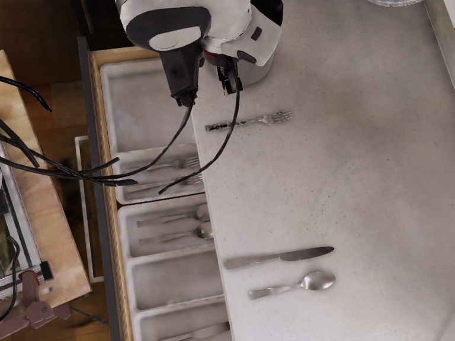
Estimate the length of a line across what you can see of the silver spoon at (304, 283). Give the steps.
True size ≈ 17.7 cm
Edge pixels: (249, 292), (335, 278)
Size in pixels = √((335 - 249)² + (292 - 278)²) = 87 px
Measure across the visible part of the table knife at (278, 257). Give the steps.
True size ≈ 22.8 cm
Edge pixels: (225, 265), (333, 250)
Size in pixels = √((333 - 225)² + (265 - 250)²) = 109 px
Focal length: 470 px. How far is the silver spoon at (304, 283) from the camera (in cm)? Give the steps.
Depth = focal length × true size / size in pixels = 470 × 17.7 / 87 = 95.6 cm
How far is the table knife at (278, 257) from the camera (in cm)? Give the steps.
Depth = focal length × true size / size in pixels = 470 × 22.8 / 109 = 98.3 cm
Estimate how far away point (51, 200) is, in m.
1.01
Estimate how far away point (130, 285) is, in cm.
103.1
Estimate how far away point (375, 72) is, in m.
1.12
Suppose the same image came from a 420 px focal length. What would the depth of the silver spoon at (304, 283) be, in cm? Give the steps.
Depth = focal length × true size / size in pixels = 420 × 17.7 / 87 = 85.4 cm
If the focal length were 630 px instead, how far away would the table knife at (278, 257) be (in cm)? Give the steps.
Depth = focal length × true size / size in pixels = 630 × 22.8 / 109 = 131.8 cm
